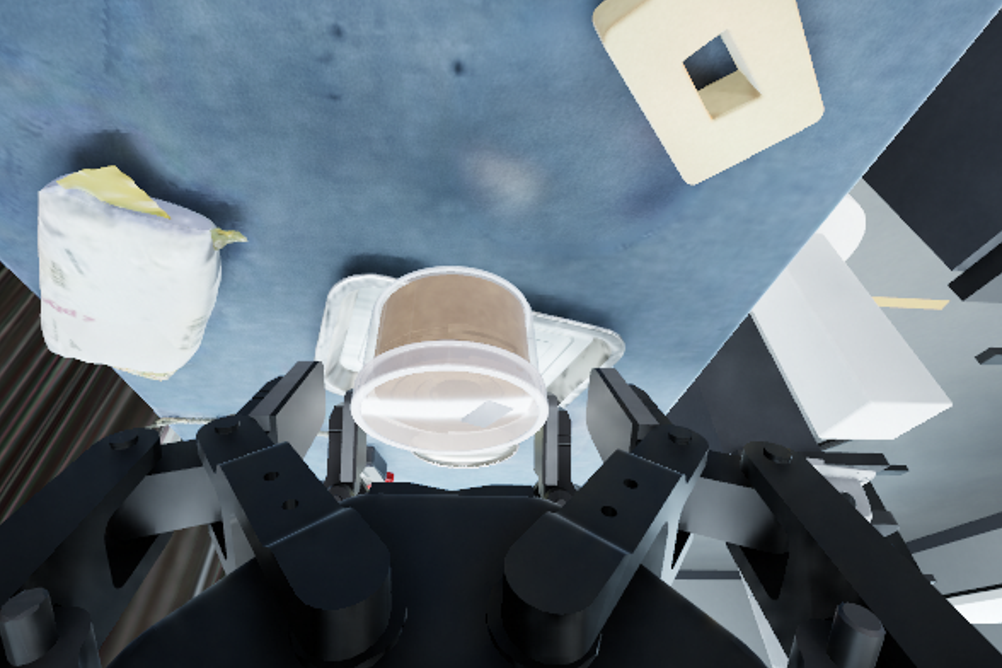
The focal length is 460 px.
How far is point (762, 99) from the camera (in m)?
0.214
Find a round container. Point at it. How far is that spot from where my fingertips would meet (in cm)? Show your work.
Where the fingertips would meet: pixel (456, 385), depth ~ 15.3 cm
Round container: pixel (459, 374), depth ~ 16.5 cm
Forward = object depth - fingertip depth = 16.5 - 15.3 = 1.2 cm
Right of the fingertips ~ 0.1 cm
Down from the fingertips ~ -0.1 cm
Distance = sqrt(forward**2 + right**2 + down**2) = sqrt(1.2**2 + 0.1**2 + (-0.1)**2) = 1.2 cm
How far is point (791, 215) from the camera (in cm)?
30.5
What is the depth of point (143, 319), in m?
0.320
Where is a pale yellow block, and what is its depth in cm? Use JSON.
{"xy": [711, 128], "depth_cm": 22.5}
